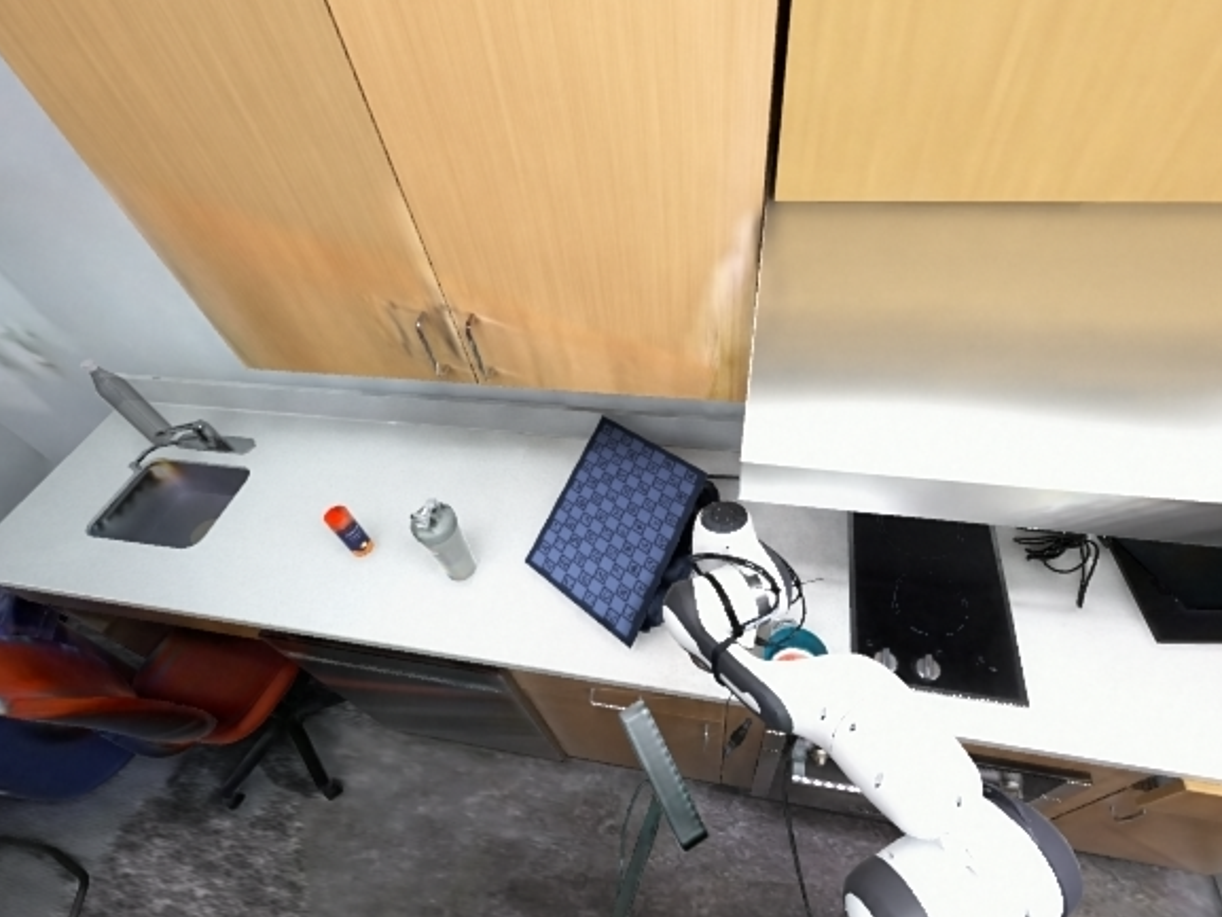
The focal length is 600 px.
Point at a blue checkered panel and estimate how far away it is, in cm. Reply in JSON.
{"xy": [594, 564], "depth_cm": 127.6}
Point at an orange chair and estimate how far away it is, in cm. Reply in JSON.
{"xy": [204, 668], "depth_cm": 163.4}
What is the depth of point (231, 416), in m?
1.757
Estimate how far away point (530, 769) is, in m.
1.900
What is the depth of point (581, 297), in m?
0.810
